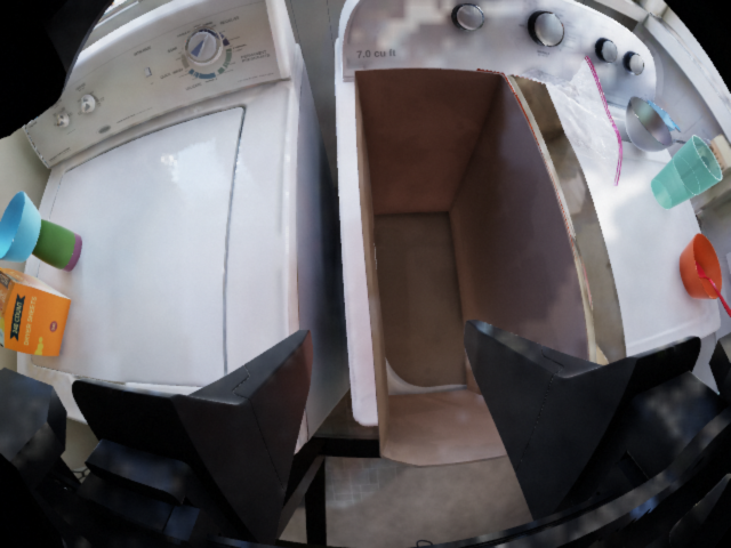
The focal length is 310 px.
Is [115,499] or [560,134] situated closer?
[115,499]

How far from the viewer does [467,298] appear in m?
0.305

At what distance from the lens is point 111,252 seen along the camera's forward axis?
371mm

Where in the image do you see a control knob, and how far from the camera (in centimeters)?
[471,18], 33.9 centimeters

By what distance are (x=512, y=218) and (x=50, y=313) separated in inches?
25.08

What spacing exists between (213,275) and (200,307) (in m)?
0.044

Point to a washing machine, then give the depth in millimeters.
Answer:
(151,300), 349 millimeters

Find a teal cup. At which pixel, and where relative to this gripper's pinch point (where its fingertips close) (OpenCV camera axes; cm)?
(687, 163), offset (51.6, -20.4, 16.5)

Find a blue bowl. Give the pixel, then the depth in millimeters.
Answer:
[22,240], 237 millimeters

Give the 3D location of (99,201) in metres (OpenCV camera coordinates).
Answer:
(-0.488, -0.133, 0.401)

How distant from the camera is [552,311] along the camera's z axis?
0.148 metres

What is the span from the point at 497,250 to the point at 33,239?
1.981 feet

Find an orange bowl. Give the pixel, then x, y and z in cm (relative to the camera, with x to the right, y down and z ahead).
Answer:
(693,282), at (55.1, 1.4, 29.9)

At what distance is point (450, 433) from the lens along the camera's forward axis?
14.7 cm

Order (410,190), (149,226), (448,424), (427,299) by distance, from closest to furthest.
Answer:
1. (448,424)
2. (410,190)
3. (427,299)
4. (149,226)

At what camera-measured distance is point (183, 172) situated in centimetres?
40.1

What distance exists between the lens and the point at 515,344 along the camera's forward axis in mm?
78

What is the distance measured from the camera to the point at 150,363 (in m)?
0.328

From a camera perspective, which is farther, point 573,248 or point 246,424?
point 573,248

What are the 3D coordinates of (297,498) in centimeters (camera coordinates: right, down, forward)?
(-15.5, 51.2, 55.5)

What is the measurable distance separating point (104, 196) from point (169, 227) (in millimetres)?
209

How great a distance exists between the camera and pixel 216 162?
0.403 meters
